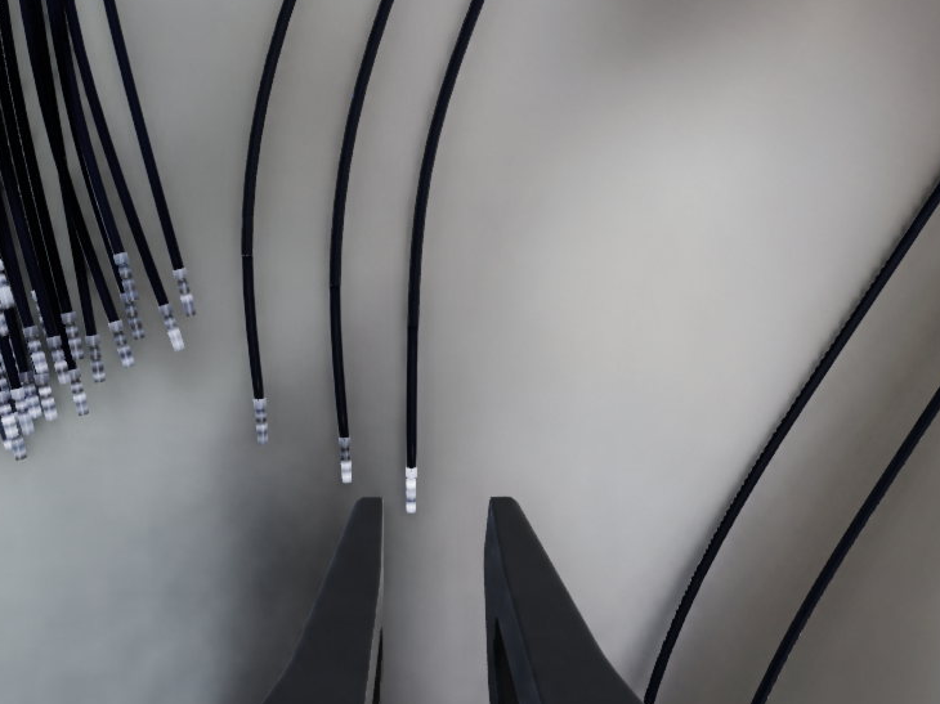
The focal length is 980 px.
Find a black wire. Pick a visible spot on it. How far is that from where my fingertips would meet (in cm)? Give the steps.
Where the fingertips would meet: at (434, 524), depth ≈ 13.0 cm
Black wire: at (411, 397), depth ≈ 15.6 cm
Forward = object depth - fingertip depth = 15.6 - 13.0 = 2.6 cm
Right of the fingertips ≈ -0.3 cm
Down from the fingertips ≈ -1.7 cm
Total distance = sqrt(forward^2 + right^2 + down^2) = sqrt(2.6^2 + (-0.3)^2 + (-1.7)^2) = 3.1 cm
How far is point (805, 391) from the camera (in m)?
0.156
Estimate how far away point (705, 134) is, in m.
0.151
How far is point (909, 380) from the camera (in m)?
0.158
